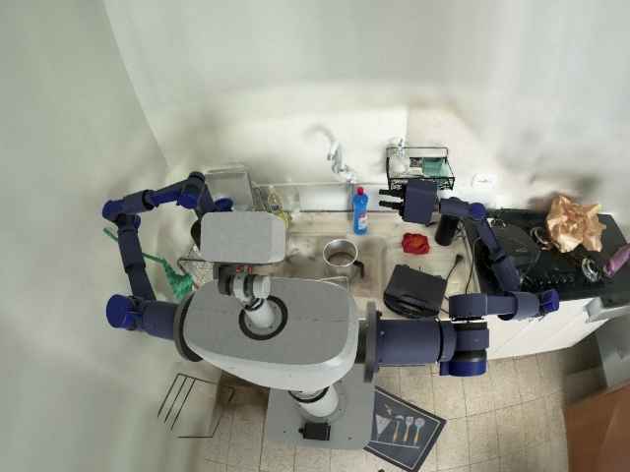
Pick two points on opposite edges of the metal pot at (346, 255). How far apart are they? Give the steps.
True size ≈ 13.7 cm
Edges: (326, 264), (357, 256)
Size in pixels = √((357 − 326)² + (264 − 256)²) = 32 px
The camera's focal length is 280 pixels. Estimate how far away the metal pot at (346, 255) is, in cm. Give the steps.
Depth = focal length × true size ÷ size in pixels = 280 × 13.7 ÷ 32 = 119.9 cm
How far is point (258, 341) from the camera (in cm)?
44.6
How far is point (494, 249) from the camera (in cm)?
71.8
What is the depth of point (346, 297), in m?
0.484
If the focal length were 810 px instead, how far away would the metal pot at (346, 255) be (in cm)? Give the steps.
Depth = focal length × true size ÷ size in pixels = 810 × 13.7 ÷ 32 = 346.8 cm
